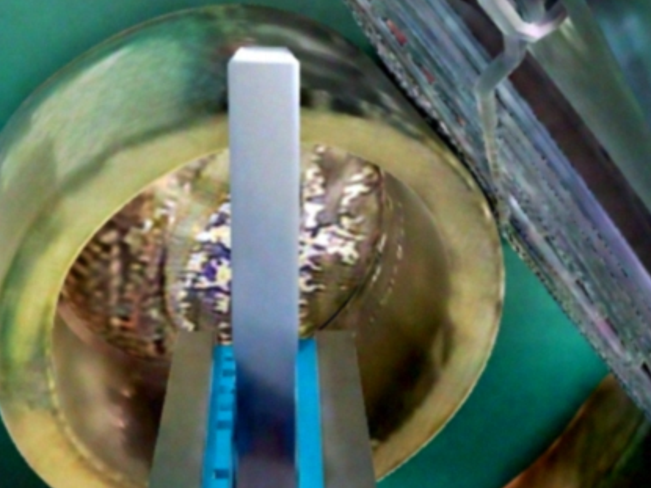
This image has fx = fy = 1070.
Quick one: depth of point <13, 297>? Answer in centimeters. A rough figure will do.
Approximately 17 cm.

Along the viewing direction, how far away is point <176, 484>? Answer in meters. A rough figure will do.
Its depth is about 0.14 m.

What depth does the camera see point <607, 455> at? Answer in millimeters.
Maybe 256 mm.

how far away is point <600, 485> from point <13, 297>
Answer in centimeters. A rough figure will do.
It comes to 15 cm.

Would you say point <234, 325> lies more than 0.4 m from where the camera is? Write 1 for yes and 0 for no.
0

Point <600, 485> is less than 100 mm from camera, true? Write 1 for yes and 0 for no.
0

